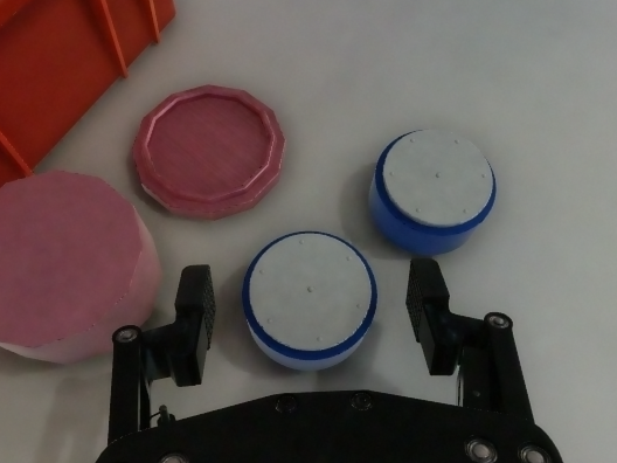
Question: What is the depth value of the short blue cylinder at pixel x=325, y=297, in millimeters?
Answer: 167 mm

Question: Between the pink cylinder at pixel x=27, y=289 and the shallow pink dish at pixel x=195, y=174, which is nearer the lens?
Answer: The pink cylinder

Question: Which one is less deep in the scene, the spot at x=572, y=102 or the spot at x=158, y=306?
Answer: The spot at x=158, y=306

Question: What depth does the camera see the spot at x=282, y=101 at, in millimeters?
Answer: 228 mm

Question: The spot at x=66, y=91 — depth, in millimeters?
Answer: 204 mm

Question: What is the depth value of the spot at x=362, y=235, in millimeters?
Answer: 203 mm

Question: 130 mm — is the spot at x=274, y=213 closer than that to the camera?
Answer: Nope

